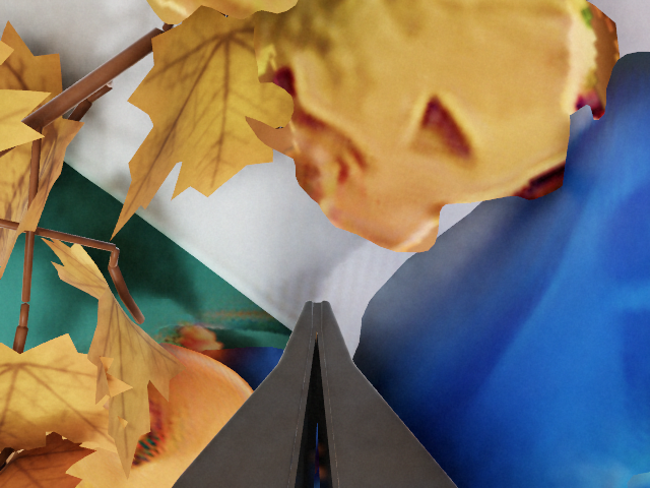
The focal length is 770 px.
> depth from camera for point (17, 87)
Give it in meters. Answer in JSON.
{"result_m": 0.169}
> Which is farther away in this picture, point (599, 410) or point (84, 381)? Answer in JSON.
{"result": "point (84, 381)"}
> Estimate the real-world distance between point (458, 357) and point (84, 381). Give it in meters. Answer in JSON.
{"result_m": 0.084}
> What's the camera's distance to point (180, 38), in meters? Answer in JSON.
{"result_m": 0.146}
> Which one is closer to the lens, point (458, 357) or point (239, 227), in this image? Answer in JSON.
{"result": "point (458, 357)"}
